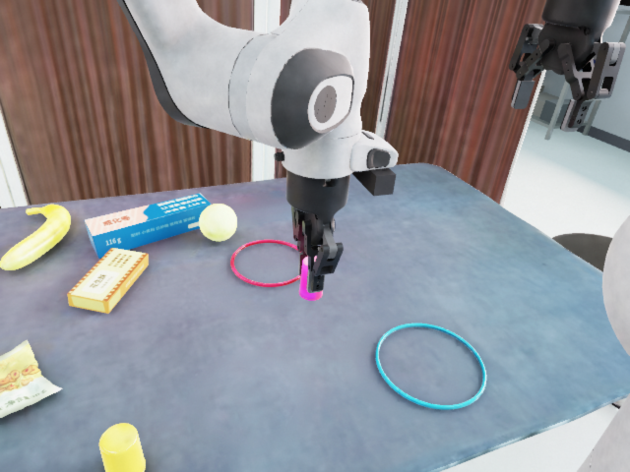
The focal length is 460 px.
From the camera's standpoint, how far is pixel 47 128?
116.7 centimetres

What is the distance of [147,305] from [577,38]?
64.9cm

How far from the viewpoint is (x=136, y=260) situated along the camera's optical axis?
717 mm

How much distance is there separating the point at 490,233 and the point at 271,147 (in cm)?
63.0

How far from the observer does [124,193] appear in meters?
1.290

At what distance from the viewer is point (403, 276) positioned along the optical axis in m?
0.773

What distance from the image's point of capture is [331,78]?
391mm

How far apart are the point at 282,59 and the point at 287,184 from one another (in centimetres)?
18.6

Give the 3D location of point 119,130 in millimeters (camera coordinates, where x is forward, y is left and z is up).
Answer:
(1193, 506, 274)

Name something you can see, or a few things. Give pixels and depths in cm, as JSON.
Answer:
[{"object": "yellow snack bag", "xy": [16, 396], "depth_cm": 50.5}, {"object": "yellow cup", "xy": [119, 451], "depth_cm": 42.5}, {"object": "pink cup", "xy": [308, 297], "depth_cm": 62.4}, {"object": "yellow ball", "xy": [211, 222], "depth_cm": 77.9}, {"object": "teal ring", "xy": [408, 324], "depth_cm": 66.6}, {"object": "yellow banana", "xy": [10, 261], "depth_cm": 69.1}]

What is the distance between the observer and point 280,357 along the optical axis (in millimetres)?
603

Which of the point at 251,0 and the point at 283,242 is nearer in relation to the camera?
the point at 283,242

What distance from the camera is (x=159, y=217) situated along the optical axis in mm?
790

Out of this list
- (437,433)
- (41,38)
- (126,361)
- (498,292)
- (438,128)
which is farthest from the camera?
(438,128)

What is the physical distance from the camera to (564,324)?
2.302 feet

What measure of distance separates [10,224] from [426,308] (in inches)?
28.78

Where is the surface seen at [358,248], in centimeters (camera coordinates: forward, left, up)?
(83.6, -7.9, -2.2)

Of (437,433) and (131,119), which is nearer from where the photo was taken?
(437,433)
